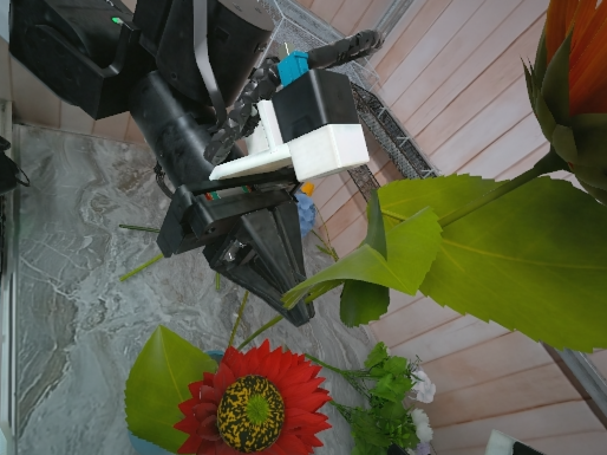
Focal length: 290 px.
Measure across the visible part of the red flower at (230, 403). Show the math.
True size: about 14.7 cm
Endpoints: (124, 391), (325, 415)
Size in pixels = sqrt((325 - 124)^2 + (415 - 391)^2) = 202 px
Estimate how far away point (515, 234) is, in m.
0.128
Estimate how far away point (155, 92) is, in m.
0.206
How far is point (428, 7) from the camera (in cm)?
71.1
